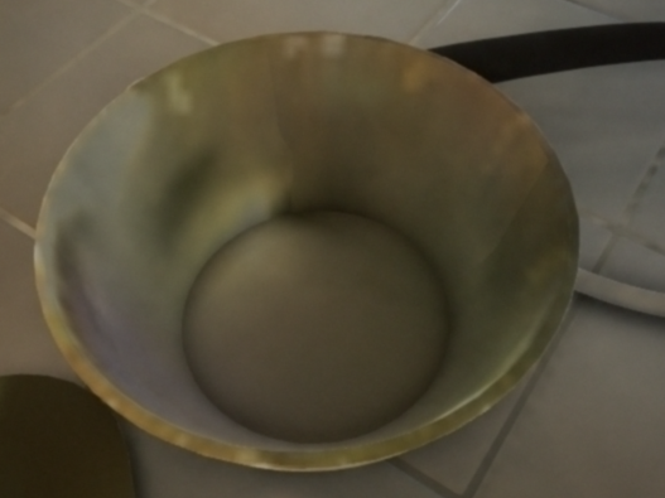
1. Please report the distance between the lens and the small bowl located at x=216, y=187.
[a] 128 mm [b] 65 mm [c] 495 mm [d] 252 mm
[d] 252 mm
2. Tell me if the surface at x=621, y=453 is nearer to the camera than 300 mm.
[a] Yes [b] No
[a] Yes
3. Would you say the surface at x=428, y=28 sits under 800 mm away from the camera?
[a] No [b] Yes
[b] Yes
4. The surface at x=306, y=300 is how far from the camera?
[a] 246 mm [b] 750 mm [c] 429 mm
[a] 246 mm
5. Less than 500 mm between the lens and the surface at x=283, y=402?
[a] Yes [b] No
[a] Yes
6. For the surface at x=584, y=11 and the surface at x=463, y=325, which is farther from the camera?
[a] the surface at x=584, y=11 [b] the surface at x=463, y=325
[a] the surface at x=584, y=11
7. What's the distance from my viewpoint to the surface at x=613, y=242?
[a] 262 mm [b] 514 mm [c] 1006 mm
[a] 262 mm
